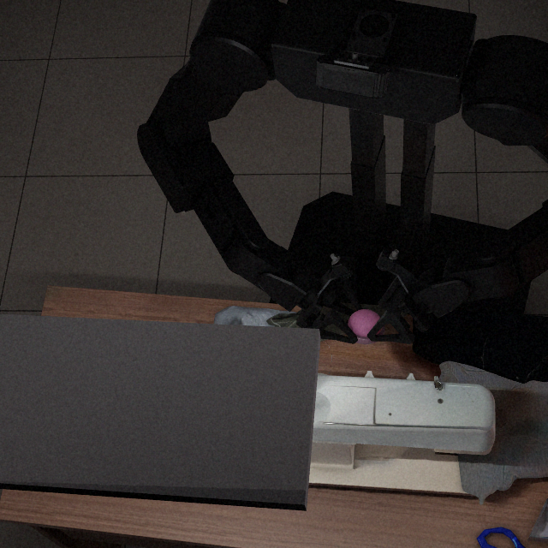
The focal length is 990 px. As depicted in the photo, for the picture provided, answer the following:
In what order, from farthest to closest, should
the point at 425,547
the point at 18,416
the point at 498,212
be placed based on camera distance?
1. the point at 498,212
2. the point at 425,547
3. the point at 18,416

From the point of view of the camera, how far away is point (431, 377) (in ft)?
5.893

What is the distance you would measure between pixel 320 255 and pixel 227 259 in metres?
0.860

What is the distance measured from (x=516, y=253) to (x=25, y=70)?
2.146 m

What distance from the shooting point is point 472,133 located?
2.906m

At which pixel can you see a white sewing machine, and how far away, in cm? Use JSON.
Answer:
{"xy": [357, 432], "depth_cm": 150.8}

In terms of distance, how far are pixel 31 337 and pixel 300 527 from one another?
2.915ft

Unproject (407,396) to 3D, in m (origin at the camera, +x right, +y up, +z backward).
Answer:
(0.204, -0.186, -1.506)

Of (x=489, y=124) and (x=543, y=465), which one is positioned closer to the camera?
(x=489, y=124)

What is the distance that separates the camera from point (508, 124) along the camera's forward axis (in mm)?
1327

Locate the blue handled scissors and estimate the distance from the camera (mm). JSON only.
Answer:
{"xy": [484, 543], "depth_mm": 1644}

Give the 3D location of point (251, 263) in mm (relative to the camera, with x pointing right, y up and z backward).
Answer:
(-38, 18, -1643)

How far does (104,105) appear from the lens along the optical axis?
309.5 cm

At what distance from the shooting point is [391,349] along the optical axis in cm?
182.9

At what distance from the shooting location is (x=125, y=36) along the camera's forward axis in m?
3.216

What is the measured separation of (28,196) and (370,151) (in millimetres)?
1529

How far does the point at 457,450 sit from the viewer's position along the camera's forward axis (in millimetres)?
1545

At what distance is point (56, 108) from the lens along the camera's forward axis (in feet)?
10.205

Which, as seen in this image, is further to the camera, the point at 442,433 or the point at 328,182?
the point at 328,182
